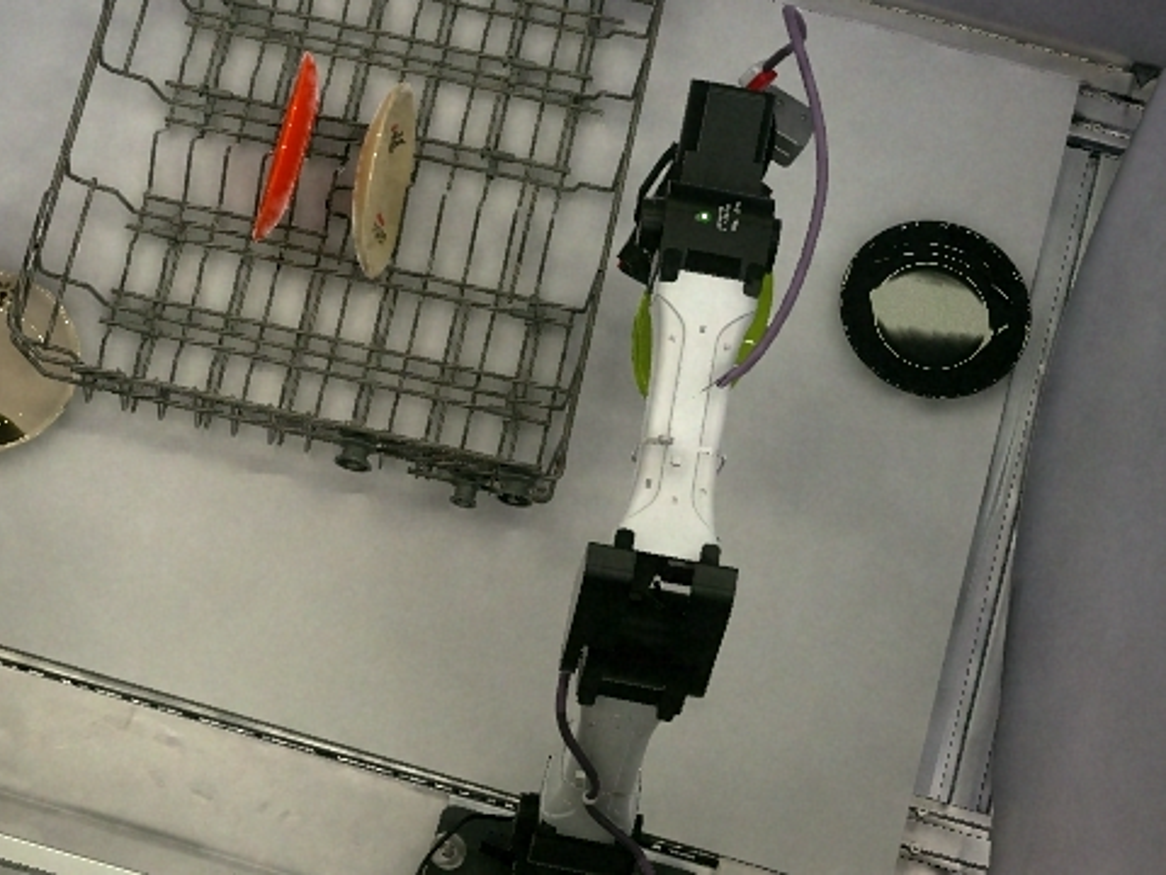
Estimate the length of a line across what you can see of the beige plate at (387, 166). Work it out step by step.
Physical size ≈ 14.5 cm
Edges: (364, 269), (401, 83)
Size in the image = √((401 − 364)² + (269 − 83)²) = 190 px
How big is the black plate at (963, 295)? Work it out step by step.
Physical size ≈ 15.2 cm
Edges: (840, 309), (1032, 309)
Size in the image = 1032 − 840 = 192 px
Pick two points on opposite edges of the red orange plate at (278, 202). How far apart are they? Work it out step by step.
Physical size ≈ 13.6 cm
Edges: (266, 235), (315, 63)
Size in the image = √((315 − 266)² + (235 − 63)²) = 179 px
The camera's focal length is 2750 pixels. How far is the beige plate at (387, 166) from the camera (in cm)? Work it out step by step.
Distance = focal length × physical size ÷ size in the image = 2750 × 14.5 ÷ 190 = 209.9 cm
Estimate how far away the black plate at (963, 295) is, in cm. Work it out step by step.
Distance = focal length × physical size ÷ size in the image = 2750 × 15.2 ÷ 192 = 217.7 cm
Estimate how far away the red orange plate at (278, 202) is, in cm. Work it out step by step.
Distance = focal length × physical size ÷ size in the image = 2750 × 13.6 ÷ 179 = 208.9 cm
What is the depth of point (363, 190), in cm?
205.8
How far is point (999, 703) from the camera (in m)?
2.09
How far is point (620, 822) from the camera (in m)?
1.85
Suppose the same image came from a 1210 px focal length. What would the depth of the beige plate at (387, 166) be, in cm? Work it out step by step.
Distance = focal length × physical size ÷ size in the image = 1210 × 14.5 ÷ 190 = 92.3 cm
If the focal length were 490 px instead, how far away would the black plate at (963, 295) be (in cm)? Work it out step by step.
Distance = focal length × physical size ÷ size in the image = 490 × 15.2 ÷ 192 = 38.8 cm
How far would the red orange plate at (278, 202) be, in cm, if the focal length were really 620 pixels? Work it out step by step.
Distance = focal length × physical size ÷ size in the image = 620 × 13.6 ÷ 179 = 47.1 cm
